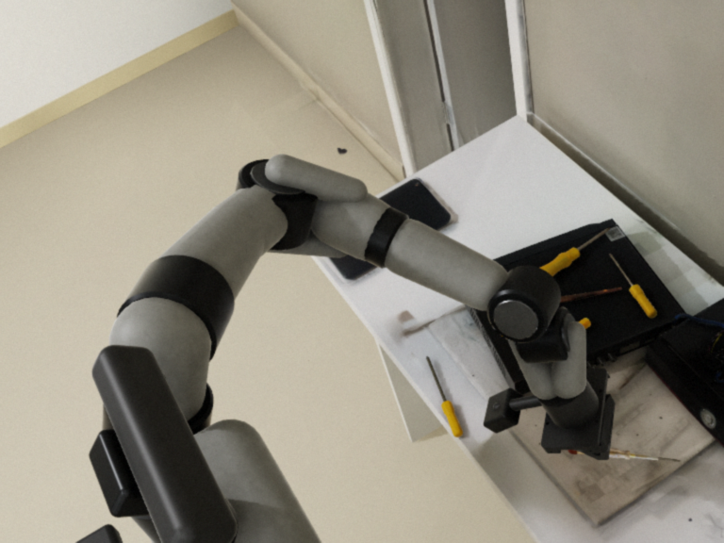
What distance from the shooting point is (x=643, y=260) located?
1319mm

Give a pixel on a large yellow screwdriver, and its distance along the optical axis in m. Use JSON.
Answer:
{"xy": [573, 252], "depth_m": 1.334}

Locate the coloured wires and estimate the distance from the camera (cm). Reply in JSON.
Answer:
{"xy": [716, 360], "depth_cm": 118.0}

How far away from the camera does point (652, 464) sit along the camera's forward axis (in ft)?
3.79

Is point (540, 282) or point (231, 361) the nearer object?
point (540, 282)

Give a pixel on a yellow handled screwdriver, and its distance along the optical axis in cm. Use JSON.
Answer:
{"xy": [457, 433], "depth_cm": 123.9}

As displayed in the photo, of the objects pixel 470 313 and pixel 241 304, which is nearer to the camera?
pixel 470 313

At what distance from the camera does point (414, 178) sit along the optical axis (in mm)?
1606

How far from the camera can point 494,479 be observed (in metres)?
1.20

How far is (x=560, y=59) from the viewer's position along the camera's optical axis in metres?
1.50

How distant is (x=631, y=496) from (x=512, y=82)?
1134 millimetres

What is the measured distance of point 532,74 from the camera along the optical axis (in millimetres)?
1614

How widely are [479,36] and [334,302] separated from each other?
2.647 ft

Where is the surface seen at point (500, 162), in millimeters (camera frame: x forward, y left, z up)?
(1585, -243, 192)

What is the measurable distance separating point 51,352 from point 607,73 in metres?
1.78

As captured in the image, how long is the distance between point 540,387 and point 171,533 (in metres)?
0.53

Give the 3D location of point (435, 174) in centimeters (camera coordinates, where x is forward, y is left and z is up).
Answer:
(160.0, -13.0, 17.2)

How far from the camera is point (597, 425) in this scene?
98.1cm

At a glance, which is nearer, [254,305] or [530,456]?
[530,456]

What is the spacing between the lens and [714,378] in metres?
1.17
